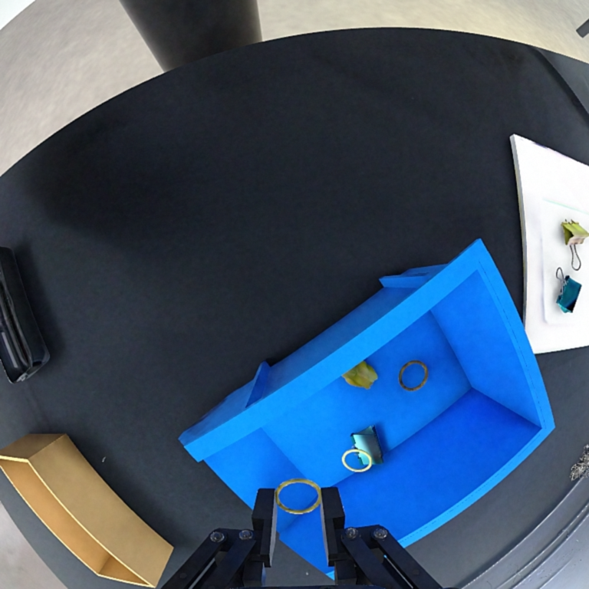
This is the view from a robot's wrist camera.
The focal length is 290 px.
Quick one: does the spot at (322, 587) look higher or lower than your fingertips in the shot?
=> lower
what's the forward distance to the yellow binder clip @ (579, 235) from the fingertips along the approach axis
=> 0.055 meters
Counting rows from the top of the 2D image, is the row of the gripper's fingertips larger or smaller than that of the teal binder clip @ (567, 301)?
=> larger
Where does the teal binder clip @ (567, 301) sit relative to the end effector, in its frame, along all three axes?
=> right 0.214 meters, up 0.080 meters and forward 0.061 meters
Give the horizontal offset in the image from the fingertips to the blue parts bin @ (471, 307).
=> right 0.080 meters
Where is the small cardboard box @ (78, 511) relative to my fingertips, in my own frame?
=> left 0.165 meters, down 0.076 meters and forward 0.026 meters
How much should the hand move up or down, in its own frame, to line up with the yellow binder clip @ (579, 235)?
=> up 0.134 meters
